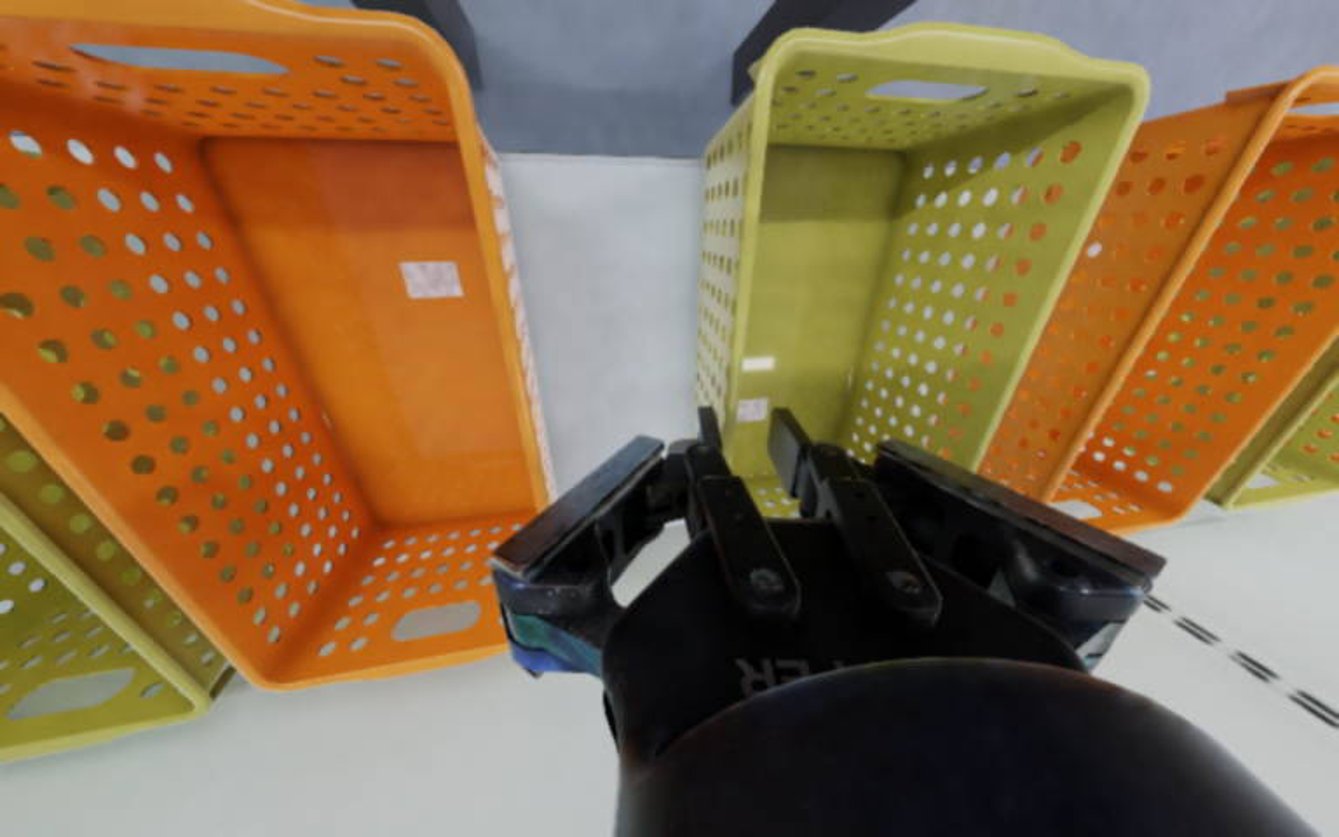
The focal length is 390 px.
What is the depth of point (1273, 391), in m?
0.266
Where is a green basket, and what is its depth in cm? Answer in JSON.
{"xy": [771, 269], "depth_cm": 26.9}
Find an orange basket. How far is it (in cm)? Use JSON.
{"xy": [347, 232], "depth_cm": 21.4}
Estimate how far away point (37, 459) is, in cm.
15.6
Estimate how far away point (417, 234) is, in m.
0.221
